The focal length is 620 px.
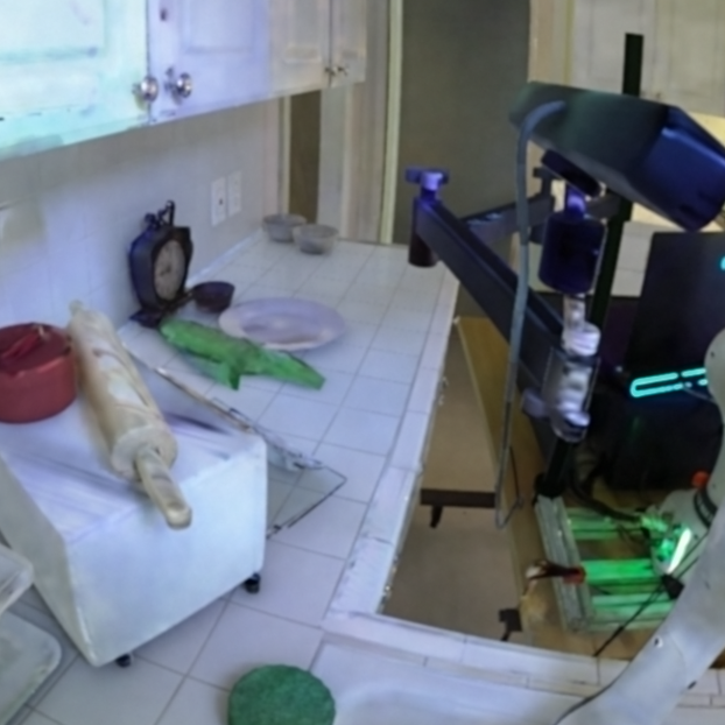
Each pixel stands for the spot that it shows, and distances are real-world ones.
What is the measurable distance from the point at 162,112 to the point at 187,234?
26.36 inches

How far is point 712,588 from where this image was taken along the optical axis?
15.68 inches

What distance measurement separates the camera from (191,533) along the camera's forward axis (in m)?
0.558

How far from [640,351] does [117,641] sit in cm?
90.8

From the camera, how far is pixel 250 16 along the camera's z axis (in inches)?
31.40

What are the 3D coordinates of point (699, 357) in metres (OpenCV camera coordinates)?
(0.649, 0.013, 1.083)

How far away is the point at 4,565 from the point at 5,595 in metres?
0.044

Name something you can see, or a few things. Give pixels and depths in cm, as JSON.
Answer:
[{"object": "rolling pin", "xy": [147, 431], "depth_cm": 49.8}, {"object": "black clock", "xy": [167, 269], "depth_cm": 120.3}]

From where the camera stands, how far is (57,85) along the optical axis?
445 millimetres

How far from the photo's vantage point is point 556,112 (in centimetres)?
23.3

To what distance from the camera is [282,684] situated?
53.1 centimetres

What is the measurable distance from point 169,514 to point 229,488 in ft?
0.457

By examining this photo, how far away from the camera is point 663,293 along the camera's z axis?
3.210ft

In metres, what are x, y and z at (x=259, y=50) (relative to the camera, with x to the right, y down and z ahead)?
(-0.143, -0.474, 0.855)

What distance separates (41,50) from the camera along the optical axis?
0.412 meters
